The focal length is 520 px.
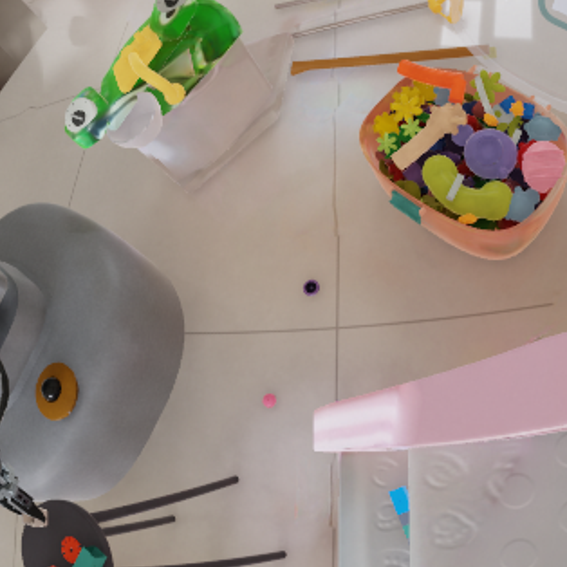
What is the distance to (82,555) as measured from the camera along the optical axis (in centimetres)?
51.5

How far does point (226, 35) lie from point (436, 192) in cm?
53.1

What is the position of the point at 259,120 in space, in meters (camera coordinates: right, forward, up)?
(-0.057, 1.131, 0.364)

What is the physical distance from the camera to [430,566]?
1.185ft

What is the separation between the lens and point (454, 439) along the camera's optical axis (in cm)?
26.2

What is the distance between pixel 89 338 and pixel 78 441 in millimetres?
172

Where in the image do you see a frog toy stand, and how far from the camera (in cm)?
(188, 46), 97.7 cm

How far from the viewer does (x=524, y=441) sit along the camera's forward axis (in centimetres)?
36.3

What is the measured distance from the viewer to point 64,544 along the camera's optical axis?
1.803ft

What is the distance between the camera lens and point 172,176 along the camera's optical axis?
1147 mm

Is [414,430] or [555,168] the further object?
[555,168]

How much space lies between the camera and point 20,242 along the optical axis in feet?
3.118

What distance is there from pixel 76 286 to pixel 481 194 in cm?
67.6

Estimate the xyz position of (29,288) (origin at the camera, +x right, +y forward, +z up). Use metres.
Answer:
(-0.436, 0.839, -0.026)

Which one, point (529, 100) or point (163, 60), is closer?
point (529, 100)

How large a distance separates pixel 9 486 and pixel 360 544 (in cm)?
34.9

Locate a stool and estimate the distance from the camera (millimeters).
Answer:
(44, 539), 565 millimeters

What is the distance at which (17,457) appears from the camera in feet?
2.589

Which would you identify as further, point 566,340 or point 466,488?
point 466,488
